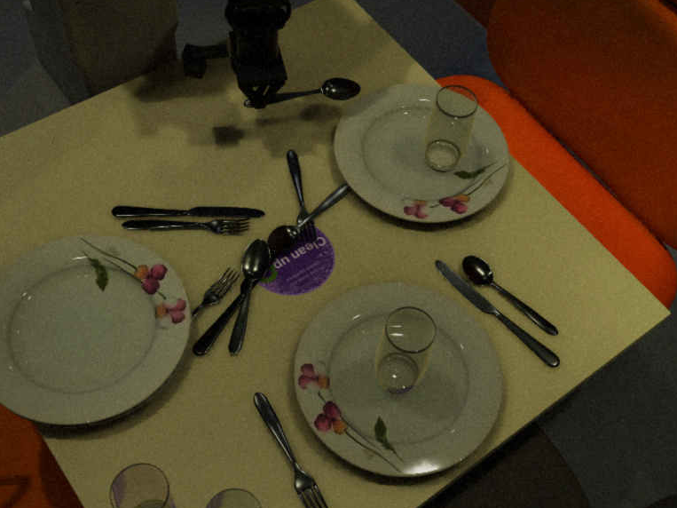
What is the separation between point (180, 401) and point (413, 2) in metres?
1.889

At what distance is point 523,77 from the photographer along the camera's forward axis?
1751mm

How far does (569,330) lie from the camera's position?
1.209 meters

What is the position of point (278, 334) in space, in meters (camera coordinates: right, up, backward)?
(-0.081, -0.108, -1.176)

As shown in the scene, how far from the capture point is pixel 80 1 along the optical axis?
126.2 cm

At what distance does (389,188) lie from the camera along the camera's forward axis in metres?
1.305

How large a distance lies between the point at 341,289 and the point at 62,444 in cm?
41.1

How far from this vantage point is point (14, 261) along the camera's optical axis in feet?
3.835

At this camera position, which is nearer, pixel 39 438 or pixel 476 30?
pixel 39 438

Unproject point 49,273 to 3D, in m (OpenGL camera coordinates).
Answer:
(-0.384, -0.025, -1.172)

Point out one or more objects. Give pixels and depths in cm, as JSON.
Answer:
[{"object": "steel knife", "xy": [476, 299], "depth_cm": 122.2}, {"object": "white floral plate", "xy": [114, 298], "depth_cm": 116.6}, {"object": "steel spoon", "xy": [350, 88], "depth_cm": 133.0}, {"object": "metal fork", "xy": [262, 405], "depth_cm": 111.7}]

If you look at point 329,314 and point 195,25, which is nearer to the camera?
point 329,314

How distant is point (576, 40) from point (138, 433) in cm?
107.2

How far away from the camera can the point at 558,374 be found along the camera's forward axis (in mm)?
1172

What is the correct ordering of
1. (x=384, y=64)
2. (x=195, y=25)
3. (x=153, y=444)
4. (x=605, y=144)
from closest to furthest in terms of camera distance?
(x=153, y=444)
(x=384, y=64)
(x=605, y=144)
(x=195, y=25)

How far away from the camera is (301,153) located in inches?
52.96

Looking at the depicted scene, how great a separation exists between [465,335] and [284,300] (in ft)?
0.827

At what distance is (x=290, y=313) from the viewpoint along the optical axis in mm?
1194
